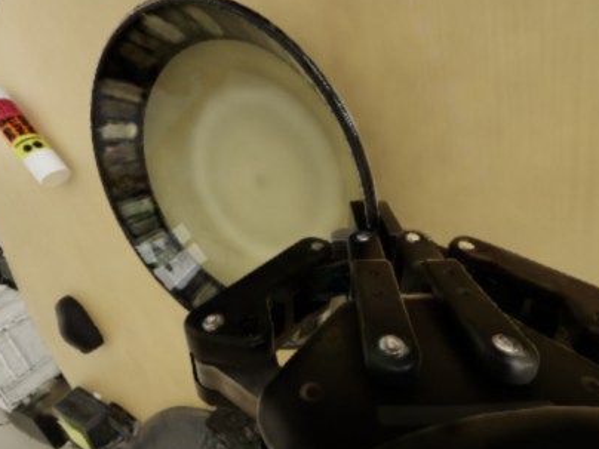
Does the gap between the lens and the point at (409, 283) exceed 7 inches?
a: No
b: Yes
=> a
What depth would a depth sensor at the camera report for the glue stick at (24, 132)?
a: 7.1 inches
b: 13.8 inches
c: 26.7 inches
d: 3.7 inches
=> b
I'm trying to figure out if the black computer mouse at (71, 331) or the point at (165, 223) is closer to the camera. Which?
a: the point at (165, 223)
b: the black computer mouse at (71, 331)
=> a
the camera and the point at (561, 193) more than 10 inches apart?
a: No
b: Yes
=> a
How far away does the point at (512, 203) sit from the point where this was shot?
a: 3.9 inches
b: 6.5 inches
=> b
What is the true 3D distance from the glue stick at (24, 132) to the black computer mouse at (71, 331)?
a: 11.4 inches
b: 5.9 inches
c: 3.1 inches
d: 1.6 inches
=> a
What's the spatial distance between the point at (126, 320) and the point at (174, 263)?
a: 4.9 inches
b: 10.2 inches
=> b
